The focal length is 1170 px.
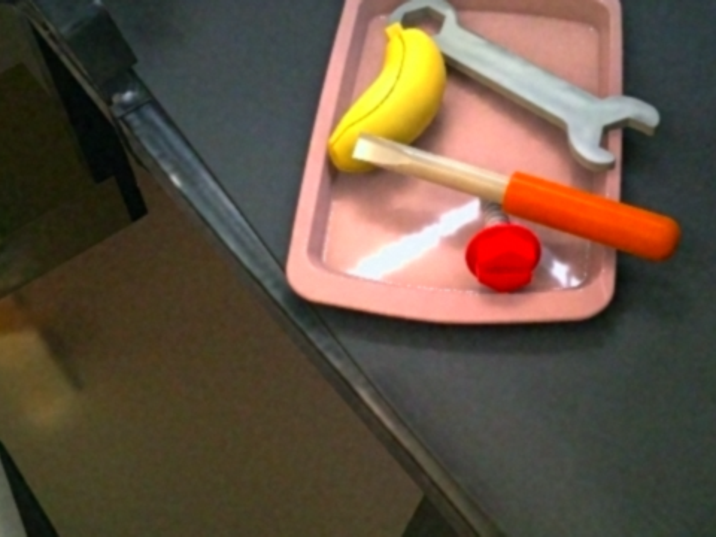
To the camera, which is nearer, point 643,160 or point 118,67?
point 643,160

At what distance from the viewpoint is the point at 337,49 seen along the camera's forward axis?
2.025 ft

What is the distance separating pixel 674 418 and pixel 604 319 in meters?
0.06

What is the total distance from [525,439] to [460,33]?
233 millimetres

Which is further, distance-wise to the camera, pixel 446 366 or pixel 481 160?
pixel 481 160

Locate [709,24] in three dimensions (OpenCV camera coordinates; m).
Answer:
(0.190, -0.132, 0.625)

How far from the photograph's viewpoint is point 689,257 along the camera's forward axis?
53.7cm

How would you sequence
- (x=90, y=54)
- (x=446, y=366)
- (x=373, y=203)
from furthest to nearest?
(x=90, y=54) → (x=373, y=203) → (x=446, y=366)

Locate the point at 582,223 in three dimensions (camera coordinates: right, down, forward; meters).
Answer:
(0.100, -0.020, 0.517)

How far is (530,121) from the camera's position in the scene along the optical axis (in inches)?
23.27

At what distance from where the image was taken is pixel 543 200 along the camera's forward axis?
1.711ft

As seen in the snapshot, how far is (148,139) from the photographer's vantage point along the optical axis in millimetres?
610

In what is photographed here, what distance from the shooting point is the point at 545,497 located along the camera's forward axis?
1.557ft

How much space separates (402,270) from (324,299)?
4.2 cm

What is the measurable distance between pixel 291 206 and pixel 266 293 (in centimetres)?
5.0

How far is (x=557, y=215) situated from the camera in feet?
1.71

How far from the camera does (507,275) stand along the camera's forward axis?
516 millimetres

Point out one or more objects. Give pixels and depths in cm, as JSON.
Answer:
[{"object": "red-headed toy screw", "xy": [503, 255], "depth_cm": 50.9}, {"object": "grey wrench", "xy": [578, 120], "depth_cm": 56.7}, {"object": "yellow banana", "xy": [384, 115], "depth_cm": 55.8}]
